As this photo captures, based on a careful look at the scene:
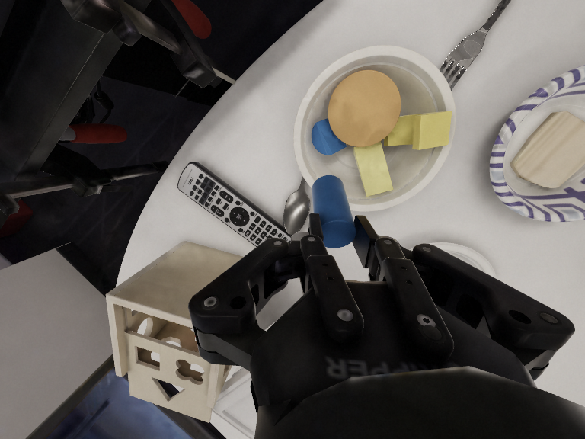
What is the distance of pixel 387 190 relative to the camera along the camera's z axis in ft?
0.823

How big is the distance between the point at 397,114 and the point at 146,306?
1.087ft

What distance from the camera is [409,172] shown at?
25.1 centimetres

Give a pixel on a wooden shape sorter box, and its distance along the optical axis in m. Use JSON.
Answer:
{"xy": [152, 287], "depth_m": 0.272}

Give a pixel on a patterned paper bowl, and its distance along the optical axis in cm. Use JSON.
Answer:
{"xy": [530, 196], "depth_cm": 26.1}

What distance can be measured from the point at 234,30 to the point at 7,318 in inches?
65.93

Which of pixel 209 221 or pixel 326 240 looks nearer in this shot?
pixel 326 240

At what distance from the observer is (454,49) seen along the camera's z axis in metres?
0.235

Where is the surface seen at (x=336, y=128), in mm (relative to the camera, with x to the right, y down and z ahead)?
(49, -101, 251)

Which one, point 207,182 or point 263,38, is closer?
point 207,182

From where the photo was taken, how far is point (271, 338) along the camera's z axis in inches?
2.78

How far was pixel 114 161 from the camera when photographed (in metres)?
1.204

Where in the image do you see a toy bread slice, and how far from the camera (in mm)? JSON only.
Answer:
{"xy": [558, 159], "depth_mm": 247}

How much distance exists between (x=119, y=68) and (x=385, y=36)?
0.315 metres

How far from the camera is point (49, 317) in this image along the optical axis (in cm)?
118.3

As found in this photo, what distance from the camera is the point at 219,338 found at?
0.077 meters

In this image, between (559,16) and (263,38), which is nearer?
(559,16)

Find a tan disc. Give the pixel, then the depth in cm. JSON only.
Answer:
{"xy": [372, 94], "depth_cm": 22.2}

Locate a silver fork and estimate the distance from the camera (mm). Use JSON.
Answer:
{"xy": [475, 43], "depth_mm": 227}

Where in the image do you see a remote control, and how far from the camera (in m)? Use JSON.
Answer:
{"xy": [202, 184], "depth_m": 0.314}

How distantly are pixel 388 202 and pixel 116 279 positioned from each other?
184.7cm

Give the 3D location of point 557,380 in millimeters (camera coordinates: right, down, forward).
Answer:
(416, 252, 353)

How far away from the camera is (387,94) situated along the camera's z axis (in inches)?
8.55
